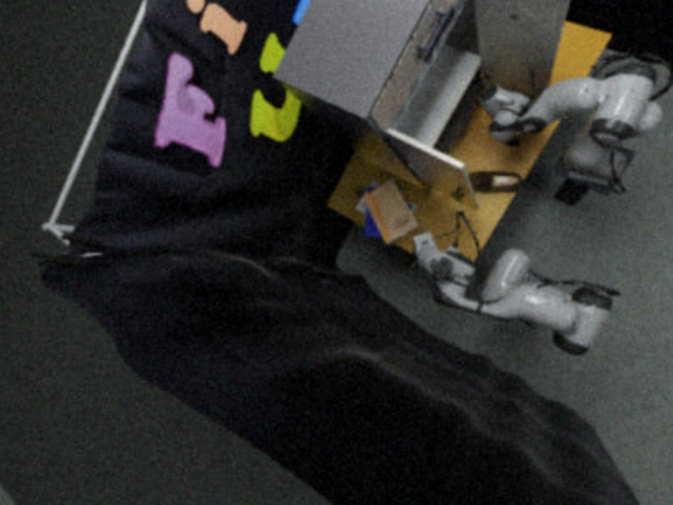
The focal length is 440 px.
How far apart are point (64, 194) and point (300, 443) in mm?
1192

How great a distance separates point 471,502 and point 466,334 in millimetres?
1744

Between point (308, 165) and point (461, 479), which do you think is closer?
point (461, 479)

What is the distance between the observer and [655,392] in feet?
7.954

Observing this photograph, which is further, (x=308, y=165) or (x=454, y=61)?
(x=308, y=165)

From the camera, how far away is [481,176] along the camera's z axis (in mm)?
2006

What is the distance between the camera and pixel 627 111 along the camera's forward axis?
125.7 centimetres

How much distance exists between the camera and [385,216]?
6.885ft

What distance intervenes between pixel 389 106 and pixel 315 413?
2.754ft

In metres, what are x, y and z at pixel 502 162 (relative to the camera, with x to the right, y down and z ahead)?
(0.750, -0.412, 2.043)

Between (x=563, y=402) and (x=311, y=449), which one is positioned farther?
(x=563, y=402)

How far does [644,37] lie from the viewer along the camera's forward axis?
7.662 feet

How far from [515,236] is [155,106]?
2182 mm

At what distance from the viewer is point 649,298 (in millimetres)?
2458

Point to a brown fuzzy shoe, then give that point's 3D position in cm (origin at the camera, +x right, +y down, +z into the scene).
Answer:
(486,178), at (65.8, -32.8, 198.5)

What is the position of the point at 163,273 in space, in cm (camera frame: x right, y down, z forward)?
(-55.2, 6.8, 135.5)

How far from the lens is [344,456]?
3.322 feet

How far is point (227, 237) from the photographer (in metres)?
1.791
